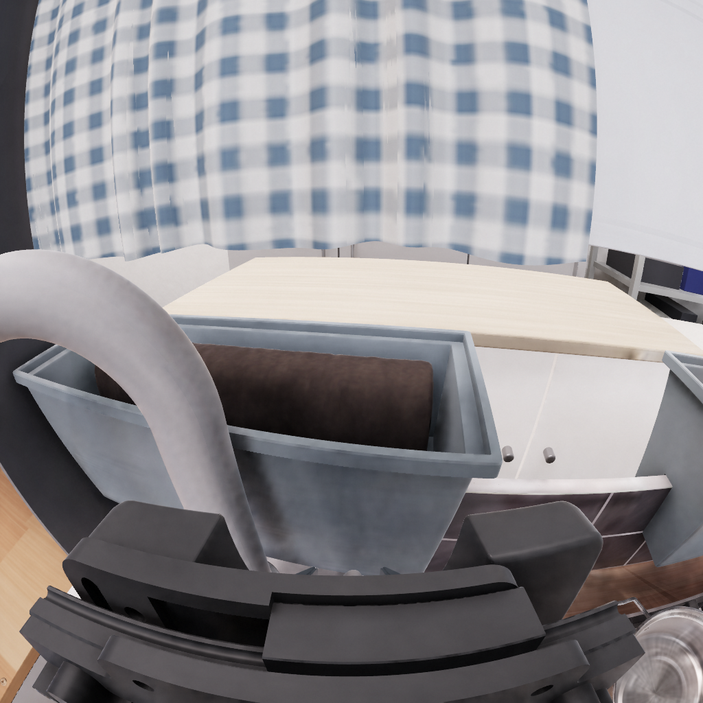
i need the depth for the point at (x=160, y=117)
(Unit: centimeters) Leave out the unit.
10.1

Estimate the true distance between the point at (x=231, y=253) and the faucet at (x=95, y=303). (Unit: centimeters) Leave out the unit.
127.7

Quick one: depth of the faucet at (x=95, y=303), in centimeters? Leave out the unit.
6.7

Please estimate how far the point at (x=511, y=120) lies from the point at (x=160, y=117). (Unit: centimeters) Leave out the unit.
12.6

